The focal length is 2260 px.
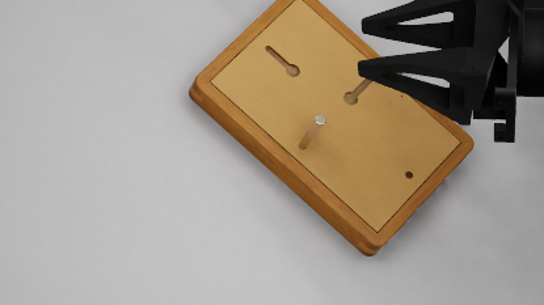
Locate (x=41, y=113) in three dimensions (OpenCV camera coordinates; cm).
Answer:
(-15.4, -2.6, 151.0)

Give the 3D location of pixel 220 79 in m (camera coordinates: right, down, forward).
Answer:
(-0.035, -0.050, 1.541)

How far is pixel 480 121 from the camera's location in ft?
5.31

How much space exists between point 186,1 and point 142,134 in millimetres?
114

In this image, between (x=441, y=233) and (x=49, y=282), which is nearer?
(x=49, y=282)

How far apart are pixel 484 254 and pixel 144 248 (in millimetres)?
245

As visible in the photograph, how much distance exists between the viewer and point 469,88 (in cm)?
141.8

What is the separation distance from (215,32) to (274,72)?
0.06m

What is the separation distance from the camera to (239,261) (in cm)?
150.7

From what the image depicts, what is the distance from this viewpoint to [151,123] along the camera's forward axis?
1533mm

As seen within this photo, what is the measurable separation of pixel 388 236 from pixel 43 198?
0.769 ft

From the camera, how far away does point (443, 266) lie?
5.103 feet

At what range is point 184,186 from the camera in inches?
59.81

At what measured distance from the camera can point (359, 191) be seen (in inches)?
60.46

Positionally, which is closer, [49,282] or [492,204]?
[49,282]

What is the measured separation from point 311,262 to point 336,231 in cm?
3.2

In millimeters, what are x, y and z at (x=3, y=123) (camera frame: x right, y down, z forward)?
(-178, -19, 1497)

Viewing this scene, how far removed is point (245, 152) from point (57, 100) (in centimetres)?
13.4

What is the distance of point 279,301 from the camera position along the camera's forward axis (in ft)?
4.93

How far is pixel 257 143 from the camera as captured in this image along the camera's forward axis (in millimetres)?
1530
